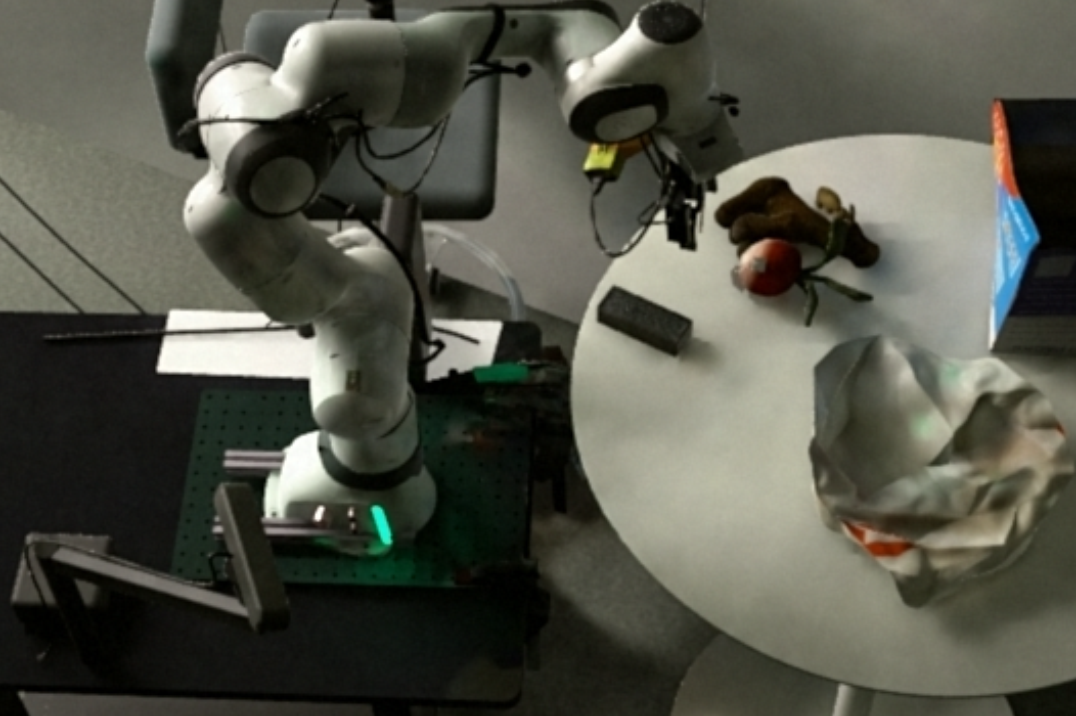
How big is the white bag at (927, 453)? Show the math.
Real span ≈ 34.9 cm
Edge pixels: (826, 352), (1024, 549)
Span in the image = √((1024 - 826)² + (549 - 352)²) = 279 px
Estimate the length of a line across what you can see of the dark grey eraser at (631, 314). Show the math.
Real span ≈ 13.2 cm
Edge pixels: (600, 300), (686, 340)
Span in the image = √((686 - 600)² + (340 - 300)²) = 95 px
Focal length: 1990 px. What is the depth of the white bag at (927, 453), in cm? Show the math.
Distance from the camera = focal length · real span / span in the image = 1990 · 34.9 / 279 = 248.9 cm
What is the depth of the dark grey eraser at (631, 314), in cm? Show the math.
Distance from the camera = focal length · real span / span in the image = 1990 · 13.2 / 95 = 276.5 cm
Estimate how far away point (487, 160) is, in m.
3.17
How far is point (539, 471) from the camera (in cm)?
280.1
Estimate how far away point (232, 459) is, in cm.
265.0
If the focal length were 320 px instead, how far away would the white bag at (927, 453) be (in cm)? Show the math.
Distance from the camera = focal length · real span / span in the image = 320 · 34.9 / 279 = 40.0 cm
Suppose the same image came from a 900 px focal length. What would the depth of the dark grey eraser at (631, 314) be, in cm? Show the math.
Distance from the camera = focal length · real span / span in the image = 900 · 13.2 / 95 = 125.1 cm
